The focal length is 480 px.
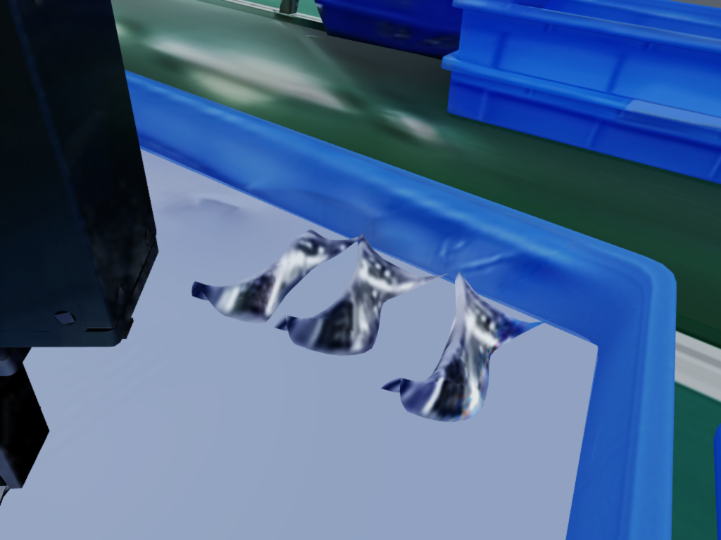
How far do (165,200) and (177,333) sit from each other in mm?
156

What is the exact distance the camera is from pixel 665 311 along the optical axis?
24.2cm

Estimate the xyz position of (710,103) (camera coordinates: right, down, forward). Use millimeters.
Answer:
(375, -179, 509)

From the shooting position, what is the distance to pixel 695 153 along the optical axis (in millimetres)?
537

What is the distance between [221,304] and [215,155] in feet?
0.611

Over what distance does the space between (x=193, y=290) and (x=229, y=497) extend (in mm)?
127

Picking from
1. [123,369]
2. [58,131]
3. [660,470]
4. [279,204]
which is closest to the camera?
[58,131]

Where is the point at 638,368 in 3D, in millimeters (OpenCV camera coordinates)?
(128, 46, 219)

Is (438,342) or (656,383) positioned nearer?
(656,383)

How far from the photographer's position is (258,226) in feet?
1.209

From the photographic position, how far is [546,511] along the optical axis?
0.209 metres

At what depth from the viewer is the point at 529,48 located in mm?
564

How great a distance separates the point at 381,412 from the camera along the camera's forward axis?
24.2cm

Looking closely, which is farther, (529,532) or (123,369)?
(123,369)

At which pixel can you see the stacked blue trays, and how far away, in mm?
[577, 110], 571 mm

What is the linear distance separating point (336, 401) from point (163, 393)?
0.087m

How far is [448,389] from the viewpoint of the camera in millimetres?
235

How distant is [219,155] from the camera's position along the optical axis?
41.1cm
